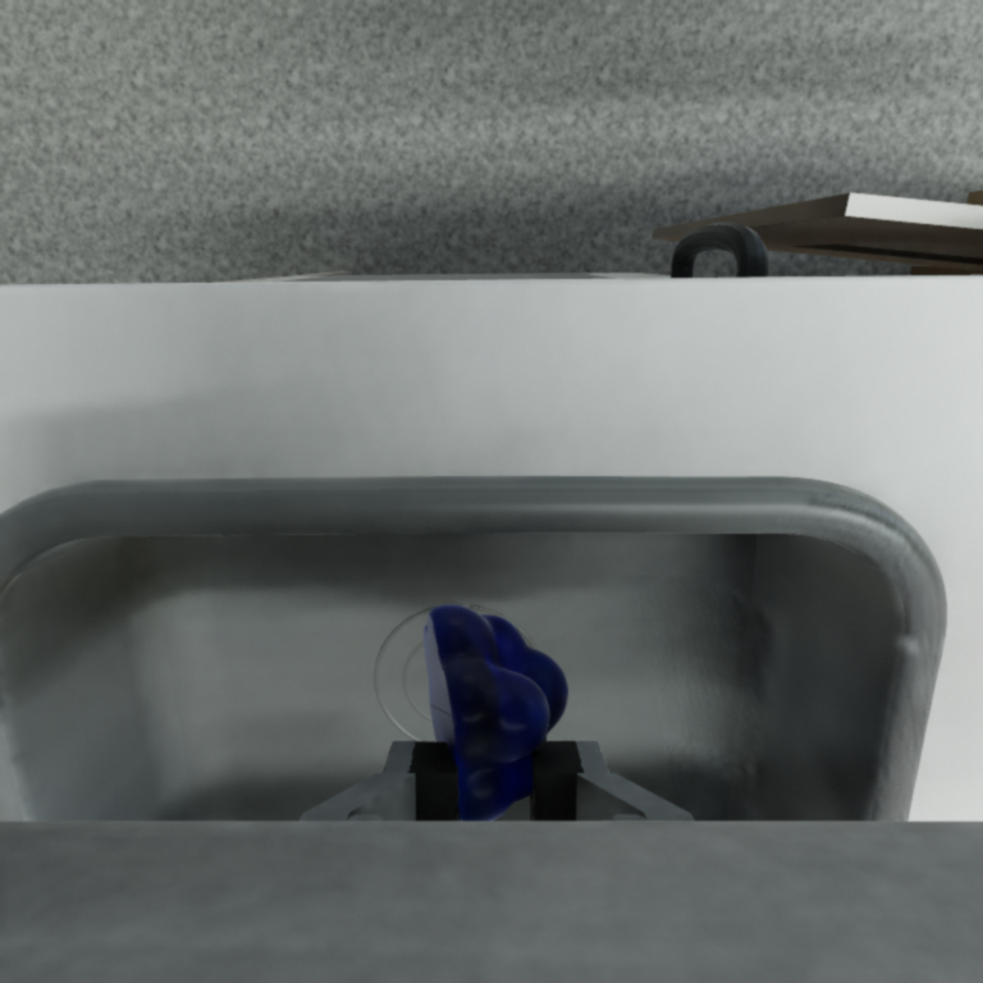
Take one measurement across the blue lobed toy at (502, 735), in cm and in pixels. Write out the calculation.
Physical size ≈ 3.9 cm
Endpoints: (490, 614), (510, 806)
Apparent size = √((510 − 490)² + (806 − 614)²) = 193 px
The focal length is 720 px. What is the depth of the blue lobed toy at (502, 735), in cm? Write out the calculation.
Depth = focal length × physical size ÷ apparent size = 720 × 3.9 ÷ 193 = 14.5 cm
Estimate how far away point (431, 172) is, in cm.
77.2
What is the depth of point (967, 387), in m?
0.161
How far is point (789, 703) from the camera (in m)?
0.227
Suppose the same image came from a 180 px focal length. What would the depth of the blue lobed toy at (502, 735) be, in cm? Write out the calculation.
Depth = focal length × physical size ÷ apparent size = 180 × 3.9 ÷ 193 = 3.6 cm
